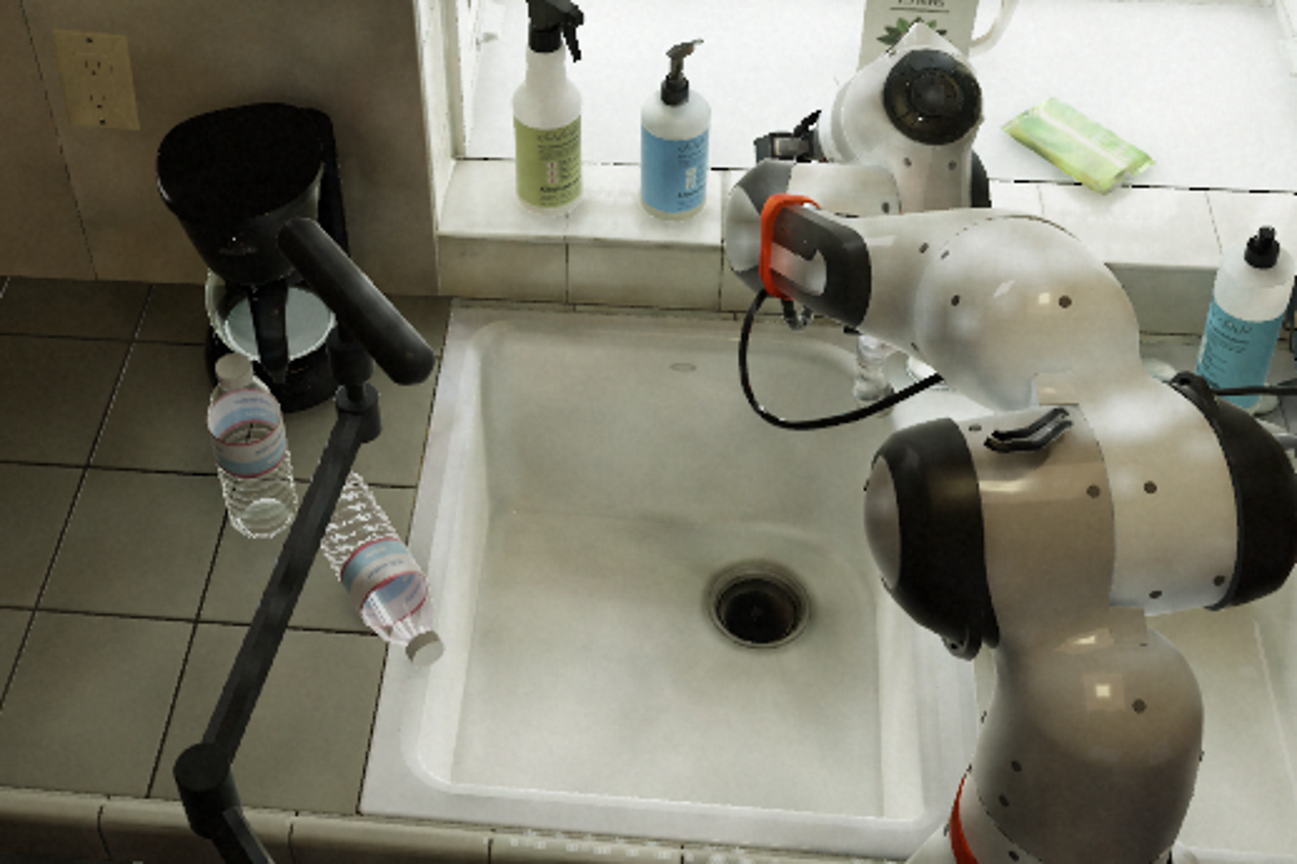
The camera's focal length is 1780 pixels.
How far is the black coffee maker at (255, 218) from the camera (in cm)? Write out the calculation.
True size ≈ 16.6 cm
Opposite edges: (237, 107), (266, 282)
Apparent size = √((266 - 237)² + (282 - 107)²) = 177 px
Distance from the camera = focal length × true size / apparent size = 1780 × 16.6 / 177 = 166.9 cm
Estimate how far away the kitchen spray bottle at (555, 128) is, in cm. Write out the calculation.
True size ≈ 6.2 cm
Opposite edges: (513, 128), (580, 128)
Apparent size = 580 - 513 = 67 px
Distance from the camera = focal length × true size / apparent size = 1780 × 6.2 / 67 = 164.7 cm
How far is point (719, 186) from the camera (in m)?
1.76
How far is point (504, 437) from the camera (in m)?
1.84
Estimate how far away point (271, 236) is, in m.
1.53
